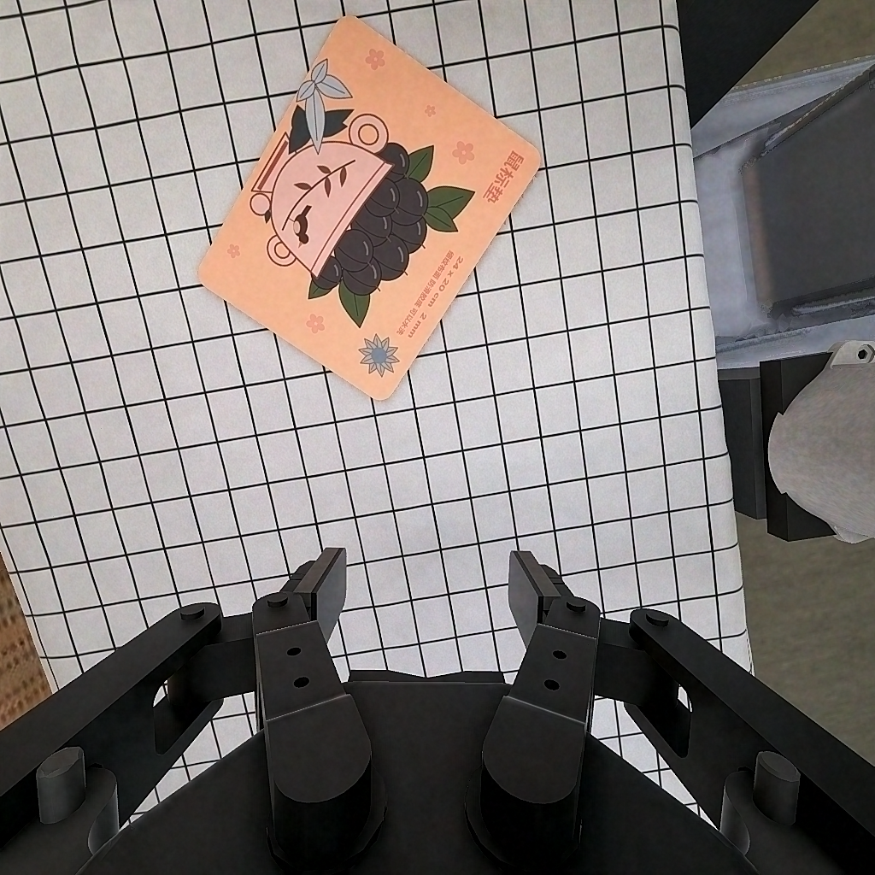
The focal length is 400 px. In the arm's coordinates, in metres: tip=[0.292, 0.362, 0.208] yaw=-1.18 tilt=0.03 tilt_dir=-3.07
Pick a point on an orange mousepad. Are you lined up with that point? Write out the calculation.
Orange mousepad: pixel (343, 269)
Where the gripper would land: (431, 460)
Offset right in the picture ≈ -0.083 m
Offset up in the picture ≈ 0.174 m
Picture right, in the arm's axes = (cos(yaw), sin(yaw)) = (cos(-1.18), sin(-1.18)) = (0.381, -0.925)
Picture up, in the arm's axes = (-sin(yaw), cos(yaw)) = (0.925, 0.381)
Move = offset right * picture right + offset up * picture up = -0.083 * (0.381, -0.925) + 0.174 * (0.925, 0.381) = (0.129, 0.143) m
Goal = tip + move = (0.292, 0.362) + (0.129, 0.143) = (0.421, 0.505) m
Length of the move = sqrt(0.129^2 + 0.143^2) = 0.193 m
Lined up (within 0.02 m)? 0.193 >= 0.02, so no
